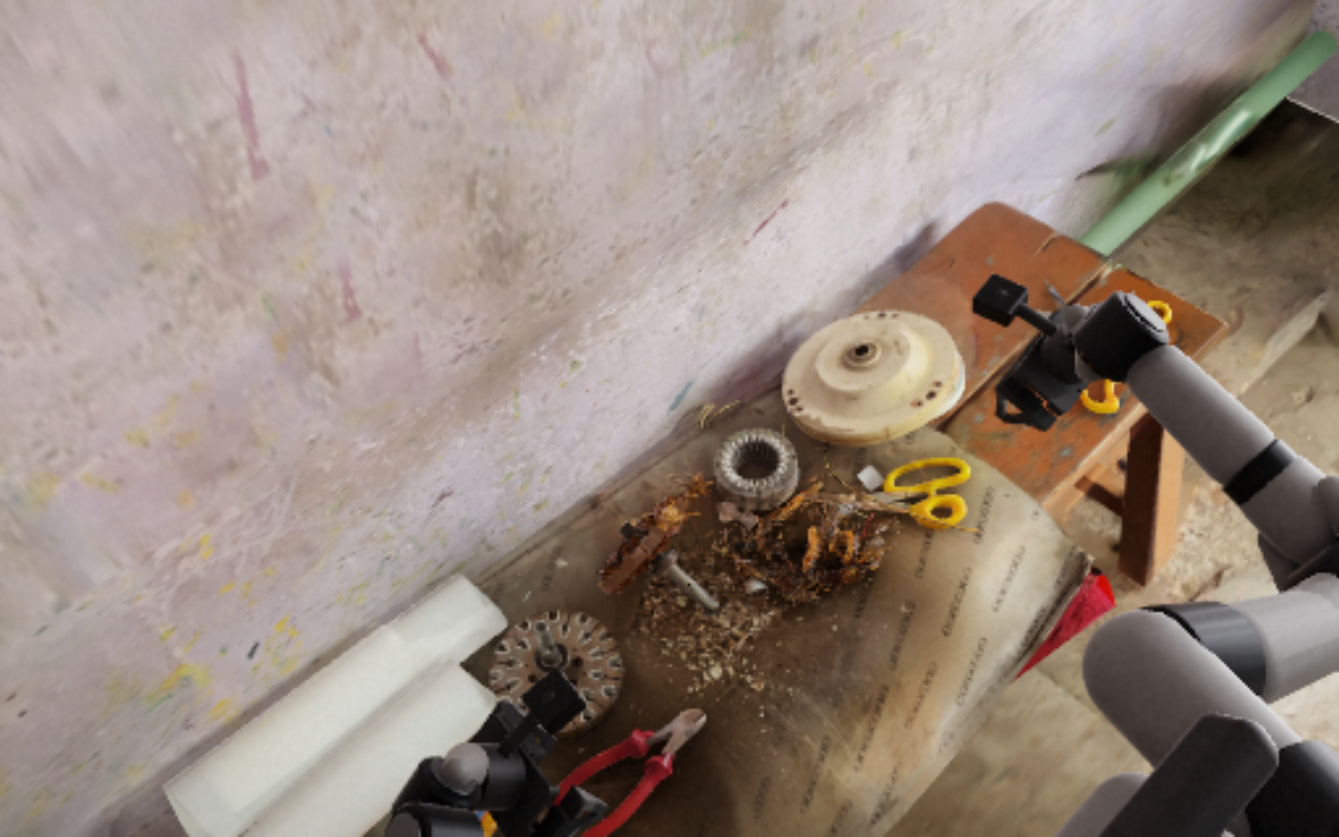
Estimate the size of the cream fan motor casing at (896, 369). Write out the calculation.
Physical size: about 20.0 cm
Edges: (787, 406), (956, 349)
Apparent size = sqrt((956 - 787)^2 + (406 - 349)^2) = 178 px
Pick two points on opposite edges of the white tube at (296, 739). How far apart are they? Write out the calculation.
Physical size: about 36.0 cm
Edges: (183, 823), (489, 599)
Apparent size = sqrt((489 - 183)^2 + (823 - 599)^2) = 379 px
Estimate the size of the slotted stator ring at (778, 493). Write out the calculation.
Physical size: about 9.3 cm
Edges: (714, 469), (797, 469)
Apparent size = 797 - 714 = 83 px
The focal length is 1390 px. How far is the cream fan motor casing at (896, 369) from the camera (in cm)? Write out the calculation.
Distance = focal length * physical size / apparent size = 1390 * 20.0 / 178 = 156.2 cm
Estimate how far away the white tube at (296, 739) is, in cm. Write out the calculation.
Distance = focal length * physical size / apparent size = 1390 * 36.0 / 379 = 132.0 cm
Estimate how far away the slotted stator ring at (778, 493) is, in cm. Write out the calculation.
Distance = focal length * physical size / apparent size = 1390 * 9.3 / 83 = 155.7 cm
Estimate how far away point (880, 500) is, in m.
1.53
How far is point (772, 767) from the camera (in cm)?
136.8
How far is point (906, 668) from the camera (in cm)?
143.1
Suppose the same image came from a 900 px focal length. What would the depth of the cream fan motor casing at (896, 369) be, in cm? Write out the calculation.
Distance = focal length * physical size / apparent size = 900 * 20.0 / 178 = 101.1 cm
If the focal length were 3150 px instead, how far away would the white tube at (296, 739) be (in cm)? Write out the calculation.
Distance = focal length * physical size / apparent size = 3150 * 36.0 / 379 = 299.2 cm
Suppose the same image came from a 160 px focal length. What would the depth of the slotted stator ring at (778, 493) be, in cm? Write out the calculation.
Distance = focal length * physical size / apparent size = 160 * 9.3 / 83 = 17.9 cm
